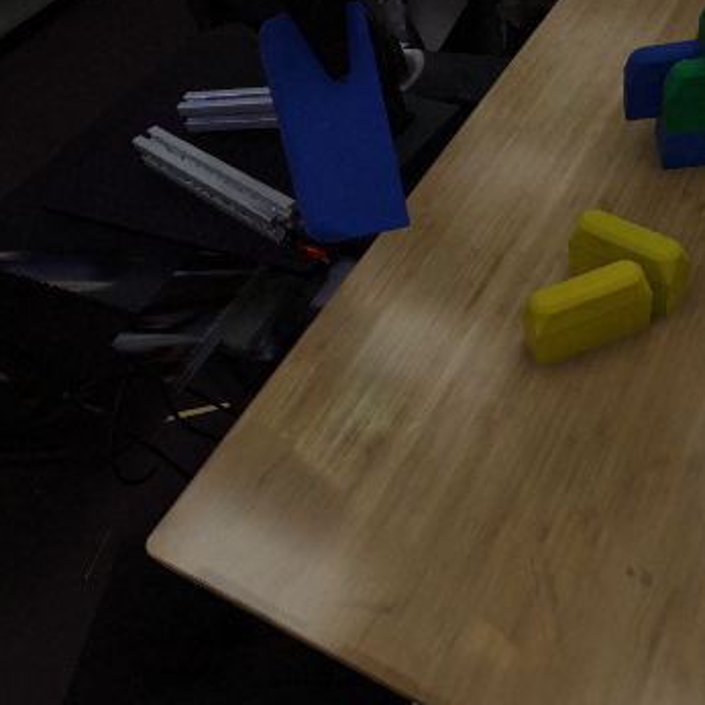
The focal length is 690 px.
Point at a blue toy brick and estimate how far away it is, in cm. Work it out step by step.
Position in the image: (355, 188)
Opposite edges: (281, 133), (387, 111)
Apparent span = √((387 − 281)² + (133 − 111)²) = 108 px
Physical span ≈ 6.3 cm
Depth = focal length × physical span / apparent span = 690 × 6.3 / 108 = 40.2 cm
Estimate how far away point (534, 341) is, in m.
0.539
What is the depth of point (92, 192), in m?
0.927
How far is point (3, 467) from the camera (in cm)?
161.8
